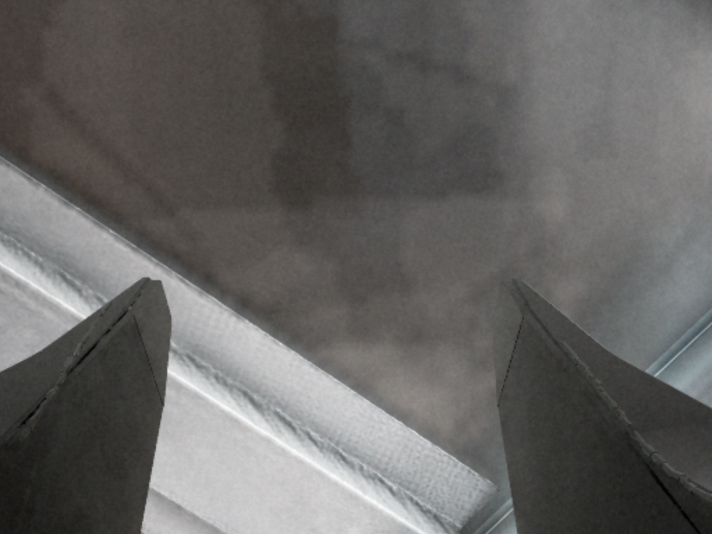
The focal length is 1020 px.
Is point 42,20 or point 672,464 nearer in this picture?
point 672,464

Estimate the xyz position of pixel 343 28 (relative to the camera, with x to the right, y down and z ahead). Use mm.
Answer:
(-3, -59, 255)

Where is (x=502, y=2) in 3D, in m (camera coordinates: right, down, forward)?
(0.036, -0.065, 0.250)

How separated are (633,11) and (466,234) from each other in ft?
0.23

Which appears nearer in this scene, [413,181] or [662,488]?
[662,488]

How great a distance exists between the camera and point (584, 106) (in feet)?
0.86

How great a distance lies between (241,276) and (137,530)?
0.15 meters

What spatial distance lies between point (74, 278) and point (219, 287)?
4.0 centimetres

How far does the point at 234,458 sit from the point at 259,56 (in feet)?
0.39

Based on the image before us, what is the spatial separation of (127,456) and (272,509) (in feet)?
0.61

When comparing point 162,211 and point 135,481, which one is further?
point 162,211

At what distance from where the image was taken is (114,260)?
0.926ft

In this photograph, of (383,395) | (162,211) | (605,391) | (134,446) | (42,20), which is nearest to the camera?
(605,391)

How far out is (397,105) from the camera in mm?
263

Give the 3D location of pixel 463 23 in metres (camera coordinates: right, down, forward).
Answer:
(0.026, -0.060, 0.253)

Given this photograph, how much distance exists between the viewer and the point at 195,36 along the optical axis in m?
0.26

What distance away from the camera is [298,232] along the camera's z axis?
0.28m

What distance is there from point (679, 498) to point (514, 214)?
0.657ft

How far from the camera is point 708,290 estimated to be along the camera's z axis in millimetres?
282

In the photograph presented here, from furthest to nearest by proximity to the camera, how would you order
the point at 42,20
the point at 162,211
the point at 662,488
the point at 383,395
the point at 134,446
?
the point at 383,395 > the point at 162,211 > the point at 42,20 > the point at 134,446 > the point at 662,488

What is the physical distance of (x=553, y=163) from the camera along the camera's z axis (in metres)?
0.27

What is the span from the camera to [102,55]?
10.22 inches

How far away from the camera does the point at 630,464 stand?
0.289ft
